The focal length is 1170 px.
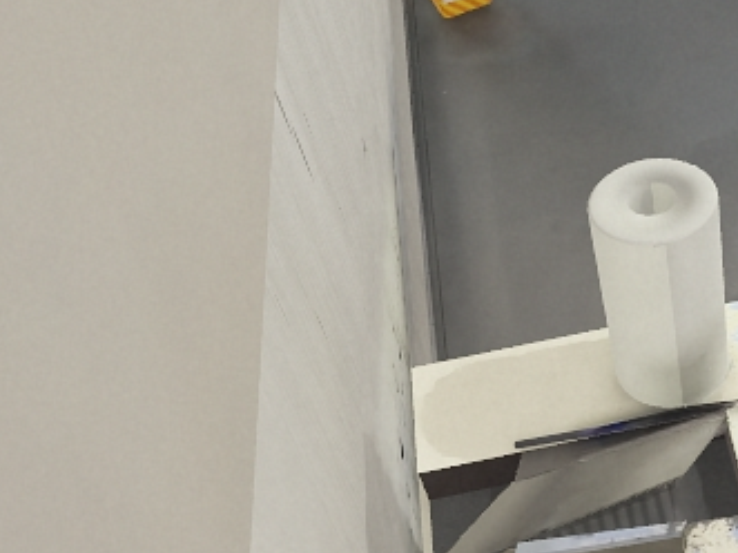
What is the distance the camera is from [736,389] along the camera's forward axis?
982 millimetres

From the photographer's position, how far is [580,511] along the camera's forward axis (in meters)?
0.971

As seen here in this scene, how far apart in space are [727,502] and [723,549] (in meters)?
0.091

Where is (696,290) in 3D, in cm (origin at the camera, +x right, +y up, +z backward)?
(25.5, -1.1, -89.1)

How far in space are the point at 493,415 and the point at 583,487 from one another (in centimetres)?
10.8

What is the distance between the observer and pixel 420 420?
105.2 cm

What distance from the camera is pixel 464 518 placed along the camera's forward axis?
101.6 centimetres

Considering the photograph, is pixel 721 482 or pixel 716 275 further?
pixel 721 482

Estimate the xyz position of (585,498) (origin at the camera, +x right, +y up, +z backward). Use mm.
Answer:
(183, -188, -969)

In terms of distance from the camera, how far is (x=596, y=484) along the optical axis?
0.968 m

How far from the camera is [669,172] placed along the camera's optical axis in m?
0.899

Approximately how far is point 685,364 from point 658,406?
0.206 feet

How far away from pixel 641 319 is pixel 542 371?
160 mm

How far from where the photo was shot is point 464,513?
3.343ft

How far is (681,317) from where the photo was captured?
0.905m
